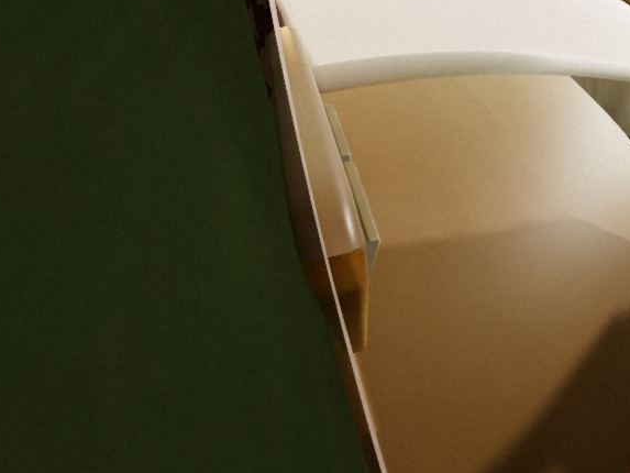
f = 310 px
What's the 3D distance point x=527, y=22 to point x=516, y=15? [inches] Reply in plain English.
Straight line: 1.3 in.

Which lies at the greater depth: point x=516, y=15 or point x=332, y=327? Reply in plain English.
Point x=516, y=15, it's more distant.

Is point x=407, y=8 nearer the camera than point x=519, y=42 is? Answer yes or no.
no

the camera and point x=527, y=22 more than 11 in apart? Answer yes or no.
yes

